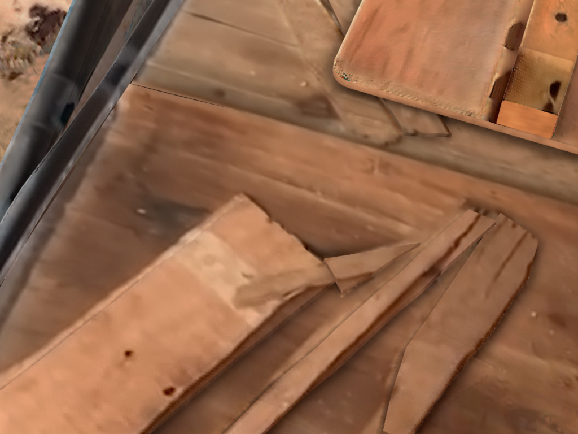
What's the distance from my viewpoint to the light wooden strip located at (149, 370), in cm? Roughly is fine.
Answer:
around 34 centimeters
Please compare the point at (451, 112) and the point at (283, 411) and say which is nearer to the camera.
Answer:
the point at (283, 411)
Straight-line distance, the point at (156, 399) to the light wooden strip located at (149, 370), in cm? Roughly is fine.
Answer:
around 1 centimeter
what depth is the thin wood slivers located at (436, 339) at
[cm] Roughly is fine.
Answer:
around 35 centimeters
Please compute the straight-line distance between the point at (107, 420) and the thin wood slivers located at (436, 339). [cm] Roughly is fine.
Answer:
around 11 centimeters
